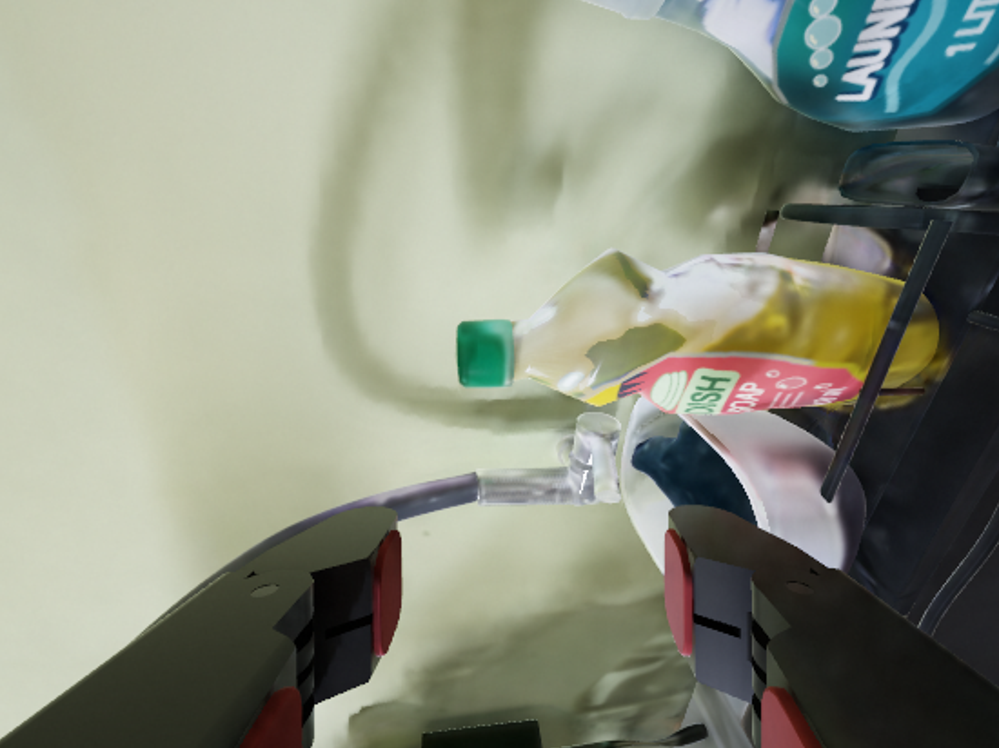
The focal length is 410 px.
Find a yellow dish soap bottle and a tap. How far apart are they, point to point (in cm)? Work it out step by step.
Yellow dish soap bottle: at (789, 344), depth ≈ 18.5 cm
Tap: at (598, 445), depth ≈ 25.2 cm
Difference in the image plane ≈ 9.6 cm
Depth difference = 25.2 - 18.5 = 6.7 cm
Total distance = √(difference in the image plane² + depth difference²) = √(9.6² + 6.7²) = 11.7 cm
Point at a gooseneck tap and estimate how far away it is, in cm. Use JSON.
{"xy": [576, 487], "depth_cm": 27.7}
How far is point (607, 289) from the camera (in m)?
0.18
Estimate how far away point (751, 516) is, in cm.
22.8
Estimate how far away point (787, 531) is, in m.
0.19
